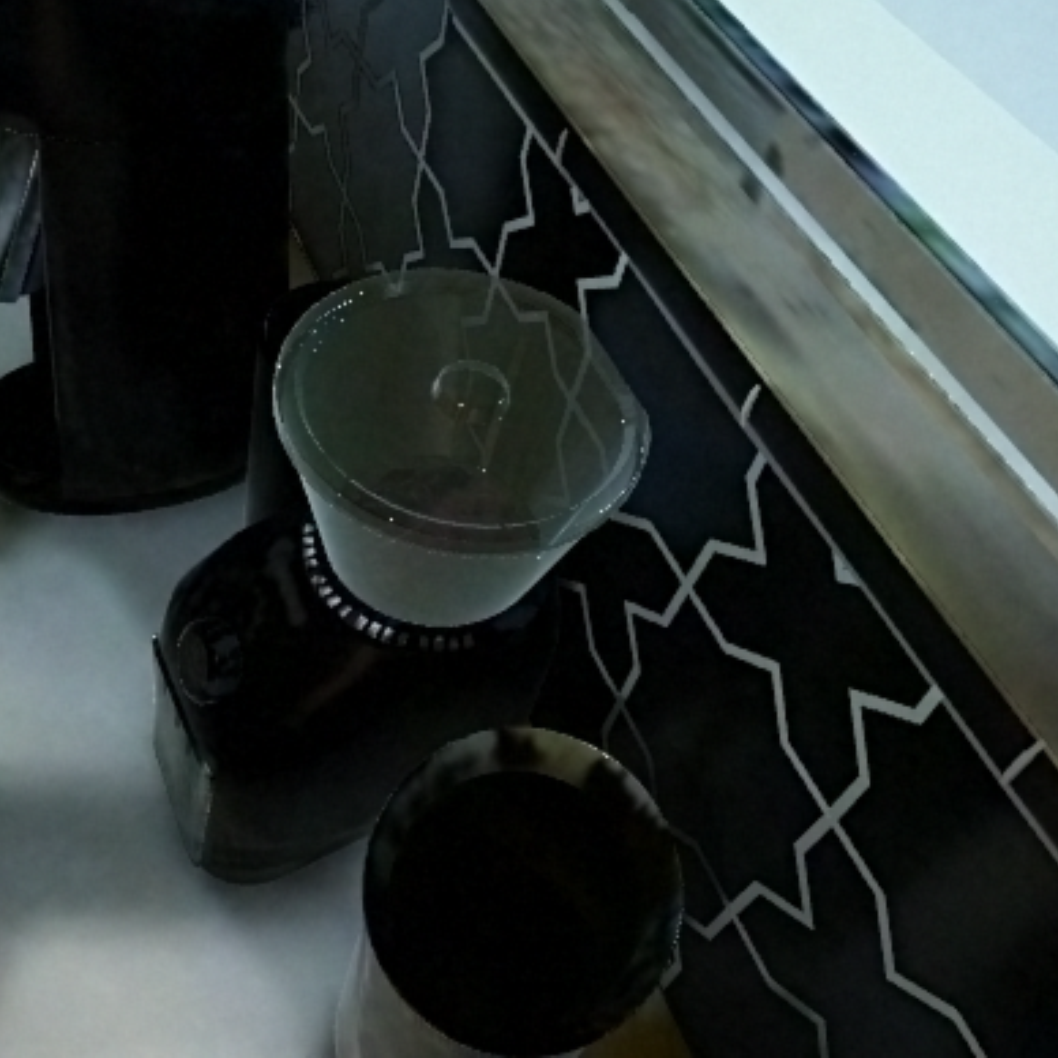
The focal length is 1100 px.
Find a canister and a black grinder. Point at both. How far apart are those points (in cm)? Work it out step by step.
Canister: pixel (503, 947), depth ≈ 55.4 cm
Black grinder: pixel (456, 609), depth ≈ 47.0 cm
Offset across the image ≈ 18.5 cm
Depth offset = 55.4 - 47.0 = 8.4 cm
Straight-line distance = sqrt(offset across the image^2 + depth offset^2) = sqrt(18.5^2 + 8.4^2) = 20.3 cm
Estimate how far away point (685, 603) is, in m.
0.483
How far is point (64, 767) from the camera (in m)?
0.559
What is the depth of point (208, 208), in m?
0.543
